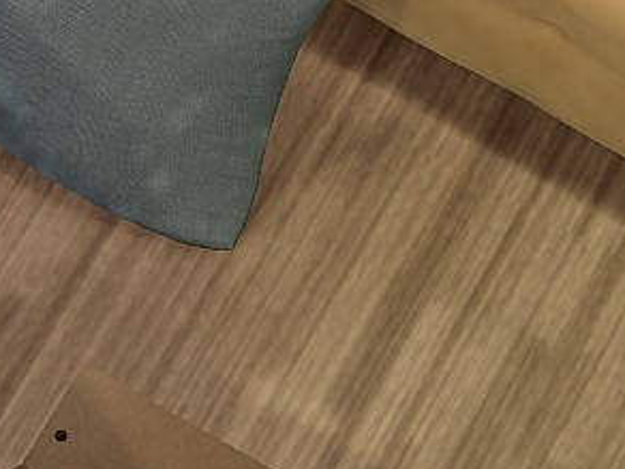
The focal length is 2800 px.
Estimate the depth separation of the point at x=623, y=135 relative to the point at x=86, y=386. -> ~37 cm.
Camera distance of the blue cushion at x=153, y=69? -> ~251 cm.
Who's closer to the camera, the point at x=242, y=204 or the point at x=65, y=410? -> The point at x=65, y=410.
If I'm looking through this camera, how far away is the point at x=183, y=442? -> ~221 cm.
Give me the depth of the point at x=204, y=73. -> ~251 cm.
